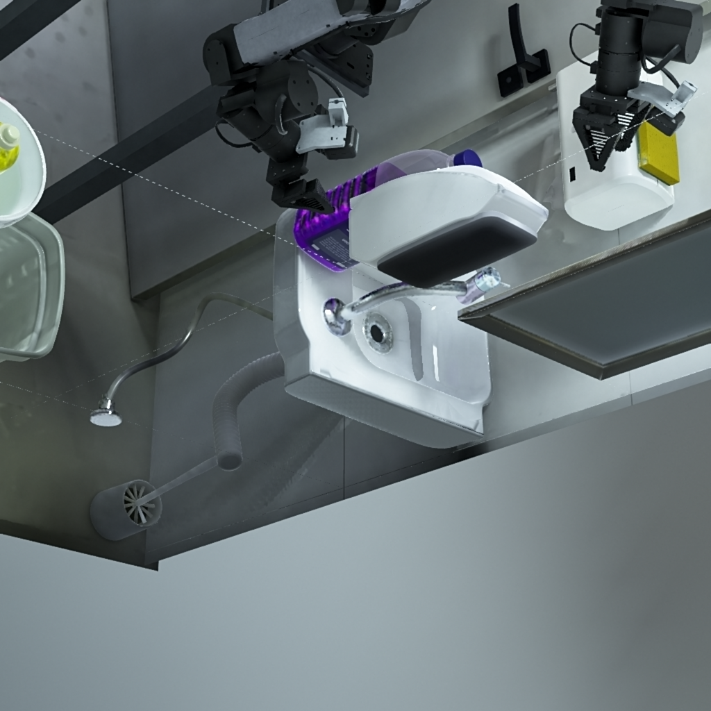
Pick the nearer of the grey water hose seen at (105, 405) and the toilet brush seen at (135, 507).
Answer:
the grey water hose
Is it the corrugated drain pipe seen at (228, 411) or the framed mirror seen at (650, 276) that's closer to the camera?
Answer:
the framed mirror
Okay, the white soap dispenser seen at (517, 223) versus the spot at (319, 298): which one's closer to the camera?
Answer:
the white soap dispenser seen at (517, 223)
Estimate the distance between the camera and the spot at (156, 157). Give it in meters.
Answer:
roughly 2.48 m
